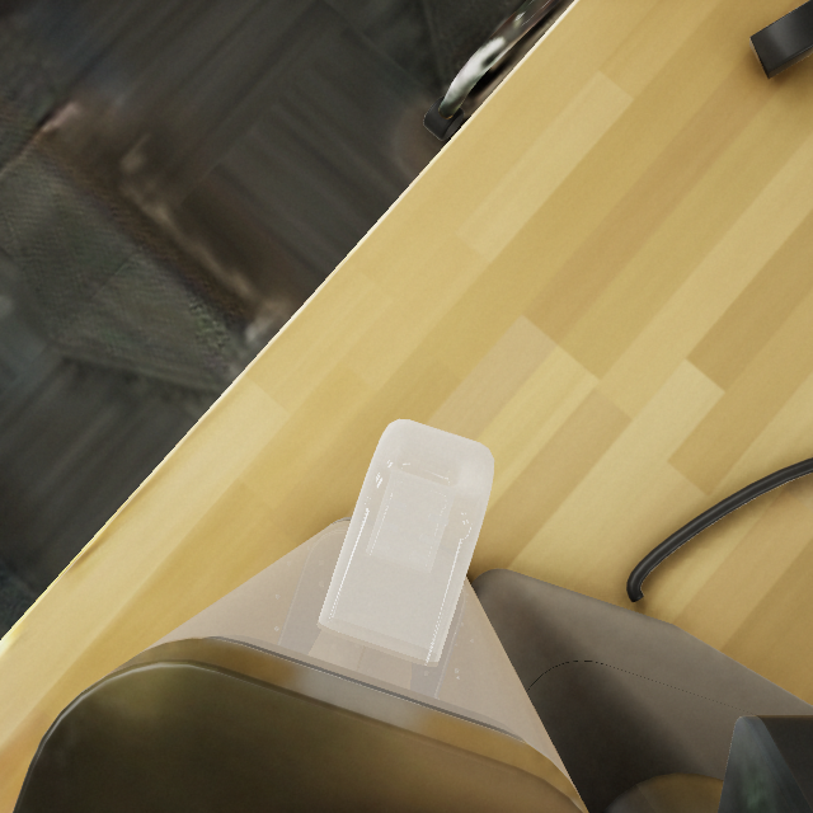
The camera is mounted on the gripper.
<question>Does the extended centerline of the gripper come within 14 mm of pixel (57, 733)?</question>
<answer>no</answer>
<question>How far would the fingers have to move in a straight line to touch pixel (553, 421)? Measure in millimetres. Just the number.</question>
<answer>339</answer>
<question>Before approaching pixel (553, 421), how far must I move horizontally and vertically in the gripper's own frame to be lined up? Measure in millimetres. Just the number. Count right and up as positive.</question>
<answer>[90, -107]</answer>
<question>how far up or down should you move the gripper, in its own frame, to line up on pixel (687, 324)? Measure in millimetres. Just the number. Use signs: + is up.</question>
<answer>-61</answer>
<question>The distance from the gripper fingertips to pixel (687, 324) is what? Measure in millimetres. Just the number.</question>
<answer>375</answer>
